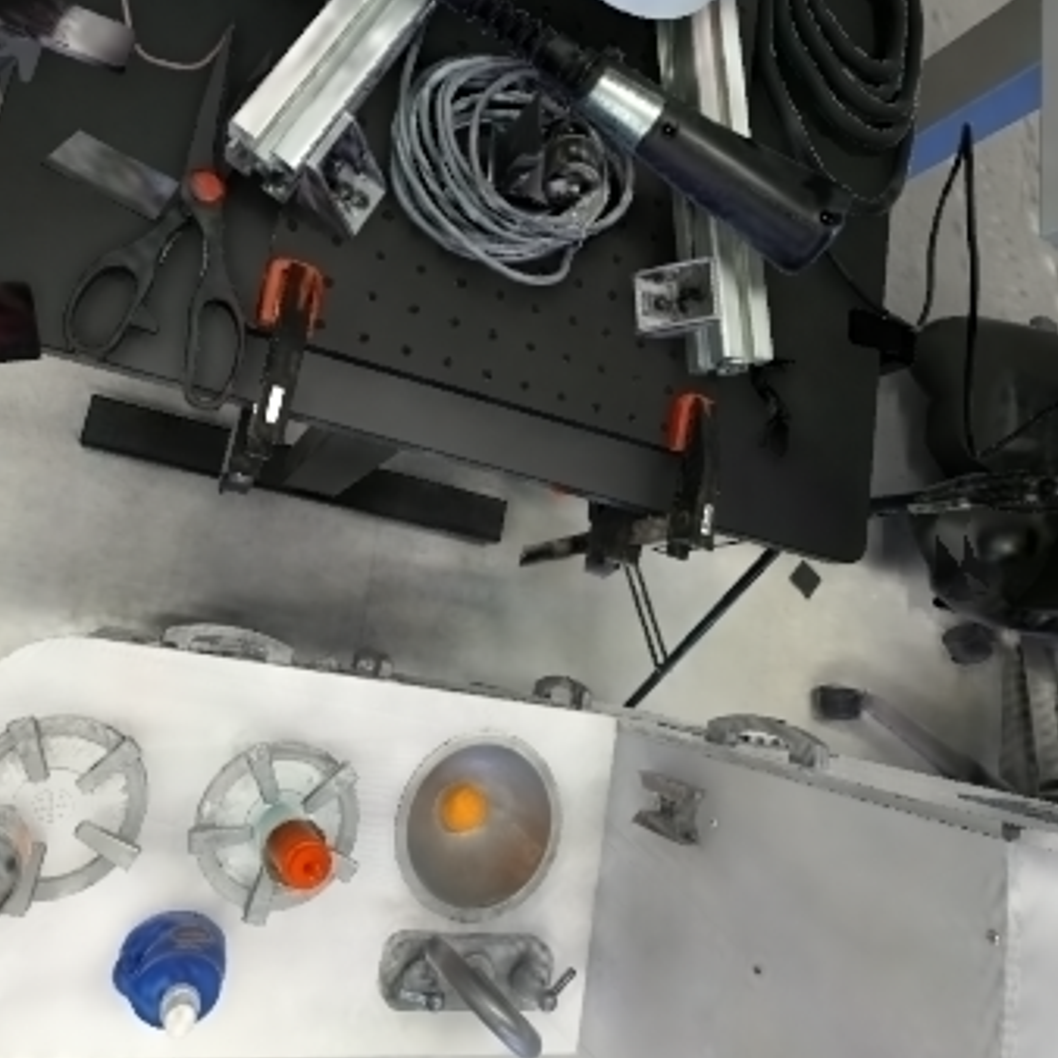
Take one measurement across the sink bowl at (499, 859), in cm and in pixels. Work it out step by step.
Actual span ~ 16.4 cm
Edges: (478, 733), (478, 922)
Span in pixels = 922 - 733 = 189 px
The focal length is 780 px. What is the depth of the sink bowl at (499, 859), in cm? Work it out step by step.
Depth = focal length * actual span / span in pixels = 780 * 16.4 / 189 = 67.7 cm
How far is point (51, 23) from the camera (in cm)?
40.1
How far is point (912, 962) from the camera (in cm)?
44.5
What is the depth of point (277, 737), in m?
0.648
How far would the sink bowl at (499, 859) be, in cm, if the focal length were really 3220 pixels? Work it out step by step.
Depth = focal length * actual span / span in pixels = 3220 * 16.4 / 189 = 279.4 cm
